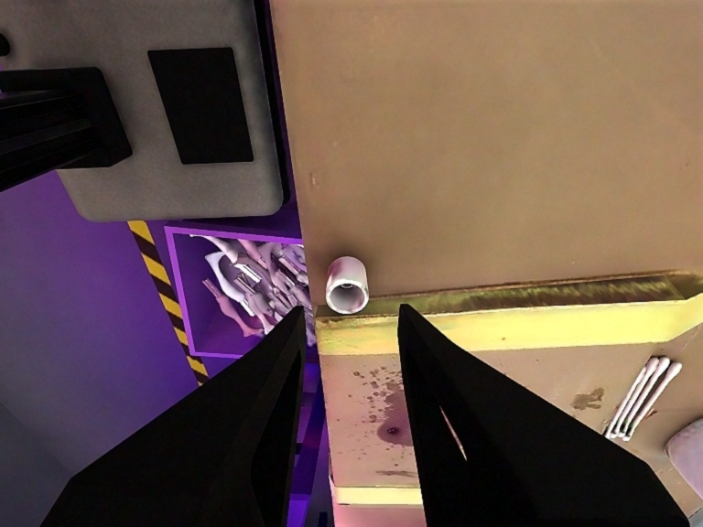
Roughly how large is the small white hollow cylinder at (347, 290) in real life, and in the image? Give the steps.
Physical size: about 2.3 cm
Opposite edges: (347, 256), (347, 313)
Apparent size = 313 - 256 = 57 px
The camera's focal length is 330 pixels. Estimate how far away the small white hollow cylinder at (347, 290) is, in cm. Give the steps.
Distance = focal length * physical size / apparent size = 330 * 2.3 / 57 = 13.3 cm
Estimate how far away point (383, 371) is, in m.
0.164
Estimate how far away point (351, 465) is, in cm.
21.3
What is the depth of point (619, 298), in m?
0.140
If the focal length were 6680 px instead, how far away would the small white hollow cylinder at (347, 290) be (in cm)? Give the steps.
Distance = focal length * physical size / apparent size = 6680 * 2.3 / 57 = 269.5 cm
